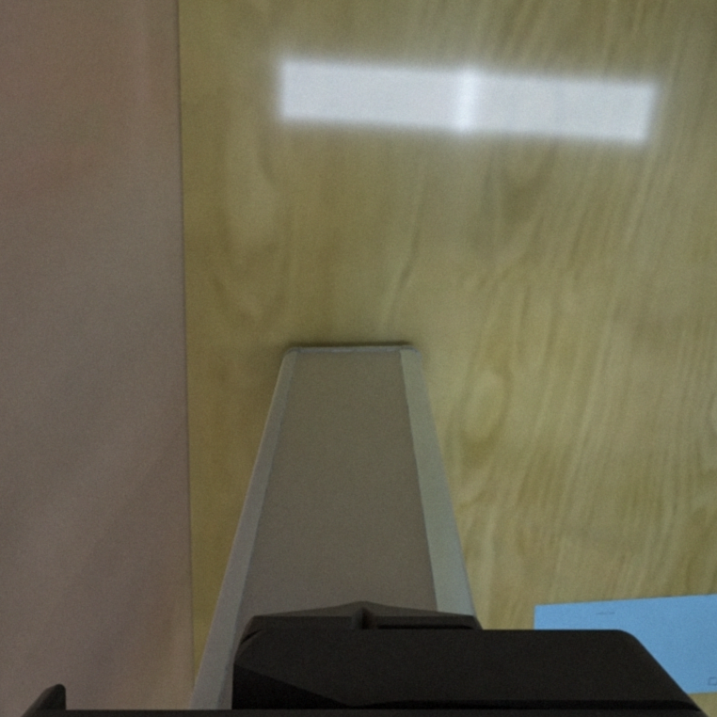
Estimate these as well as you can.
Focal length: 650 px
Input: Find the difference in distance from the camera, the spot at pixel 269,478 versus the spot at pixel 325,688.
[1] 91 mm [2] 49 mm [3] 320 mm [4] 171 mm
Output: 4
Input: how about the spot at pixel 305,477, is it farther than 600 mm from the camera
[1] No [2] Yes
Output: 1
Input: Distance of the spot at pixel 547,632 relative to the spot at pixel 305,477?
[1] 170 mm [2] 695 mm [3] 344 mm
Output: 1
